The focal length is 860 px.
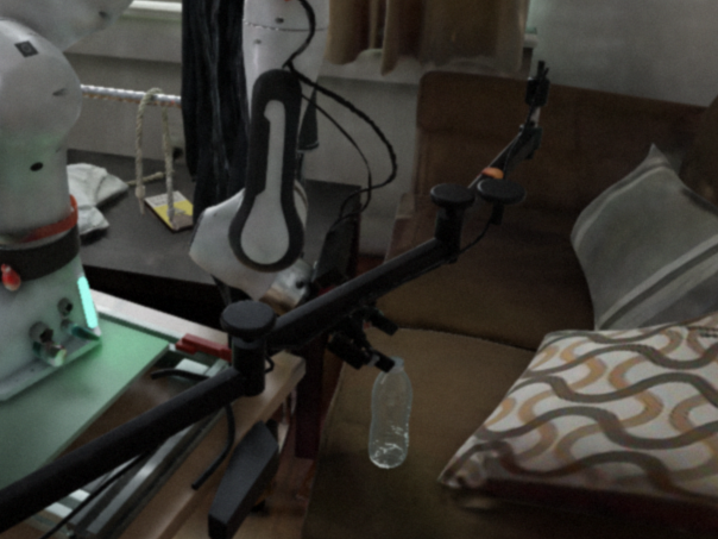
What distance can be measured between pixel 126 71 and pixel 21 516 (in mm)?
2242

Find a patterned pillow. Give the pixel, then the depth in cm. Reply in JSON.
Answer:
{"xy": [686, 399], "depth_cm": 129.6}

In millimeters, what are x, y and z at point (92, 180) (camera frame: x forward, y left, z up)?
(2071, 651, 217)

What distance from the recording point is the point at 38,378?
0.992 metres

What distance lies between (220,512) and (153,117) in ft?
6.481

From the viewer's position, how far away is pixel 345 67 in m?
2.441

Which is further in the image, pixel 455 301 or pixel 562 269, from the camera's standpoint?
pixel 562 269

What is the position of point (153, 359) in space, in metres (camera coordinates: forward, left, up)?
(1.049, 0.251, -0.111)

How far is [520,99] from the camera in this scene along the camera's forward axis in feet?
6.941

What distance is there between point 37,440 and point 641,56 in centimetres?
202.3

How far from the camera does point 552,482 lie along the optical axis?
4.081 feet

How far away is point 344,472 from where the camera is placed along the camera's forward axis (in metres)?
1.398

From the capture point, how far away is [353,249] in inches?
90.70

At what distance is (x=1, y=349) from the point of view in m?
0.959

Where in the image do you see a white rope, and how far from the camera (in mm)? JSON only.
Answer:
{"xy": [139, 165], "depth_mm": 1618}

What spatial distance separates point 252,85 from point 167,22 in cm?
151.5

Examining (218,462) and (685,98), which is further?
(685,98)

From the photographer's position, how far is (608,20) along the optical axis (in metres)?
2.369

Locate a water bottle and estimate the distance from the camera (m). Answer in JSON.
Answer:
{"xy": [386, 396], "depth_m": 1.318}

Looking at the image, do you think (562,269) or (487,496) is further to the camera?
(562,269)
